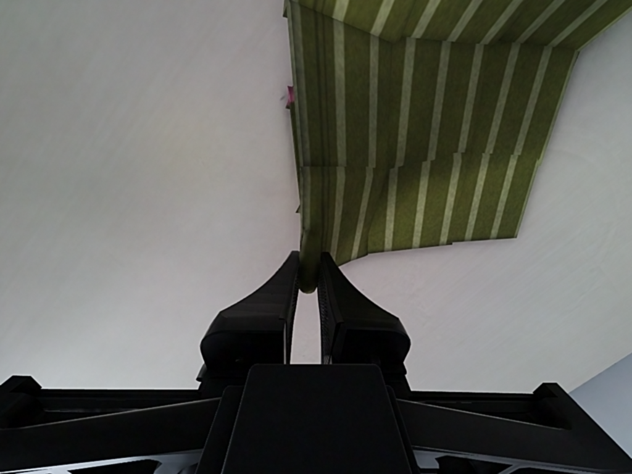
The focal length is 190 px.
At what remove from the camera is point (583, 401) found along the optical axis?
0.831ft

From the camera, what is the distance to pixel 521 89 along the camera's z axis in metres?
0.14

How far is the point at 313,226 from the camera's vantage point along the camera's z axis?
0.12 m

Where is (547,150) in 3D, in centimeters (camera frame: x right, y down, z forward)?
(20.4, -7.6, 16.6)

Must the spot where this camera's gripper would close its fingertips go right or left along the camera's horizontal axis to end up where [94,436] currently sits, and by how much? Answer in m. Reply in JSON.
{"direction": "left", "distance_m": 0.039}

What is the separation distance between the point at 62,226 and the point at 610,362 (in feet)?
2.09

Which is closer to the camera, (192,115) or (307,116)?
(307,116)

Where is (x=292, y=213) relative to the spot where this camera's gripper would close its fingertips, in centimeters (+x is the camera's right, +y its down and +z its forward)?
(-1.6, -3.8, 3.8)

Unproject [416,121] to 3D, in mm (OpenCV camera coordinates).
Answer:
(72, -83, 135)

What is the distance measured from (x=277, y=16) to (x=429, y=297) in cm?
26.8

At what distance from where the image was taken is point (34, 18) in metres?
0.12

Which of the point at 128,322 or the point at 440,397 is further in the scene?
the point at 128,322

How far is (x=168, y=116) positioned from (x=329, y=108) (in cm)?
12.0

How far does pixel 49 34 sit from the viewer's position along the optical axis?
0.12 meters

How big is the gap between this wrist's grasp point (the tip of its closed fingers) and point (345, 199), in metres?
0.05

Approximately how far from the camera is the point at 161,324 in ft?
0.61

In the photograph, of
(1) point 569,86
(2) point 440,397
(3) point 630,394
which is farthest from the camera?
(3) point 630,394

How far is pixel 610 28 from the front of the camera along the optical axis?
0.469 feet

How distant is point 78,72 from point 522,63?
310 millimetres

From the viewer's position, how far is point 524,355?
237 millimetres

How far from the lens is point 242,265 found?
0.17 m

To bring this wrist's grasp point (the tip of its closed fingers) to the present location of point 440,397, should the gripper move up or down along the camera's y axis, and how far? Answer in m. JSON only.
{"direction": "down", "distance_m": 0.034}

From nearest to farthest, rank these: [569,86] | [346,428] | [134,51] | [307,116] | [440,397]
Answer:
[346,428] < [440,397] < [307,116] < [134,51] < [569,86]

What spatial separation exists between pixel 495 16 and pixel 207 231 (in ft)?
0.81

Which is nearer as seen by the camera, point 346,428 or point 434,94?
point 346,428

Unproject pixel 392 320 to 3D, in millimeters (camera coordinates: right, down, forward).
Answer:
(24, 27, 60)

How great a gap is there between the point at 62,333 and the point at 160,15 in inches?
11.10
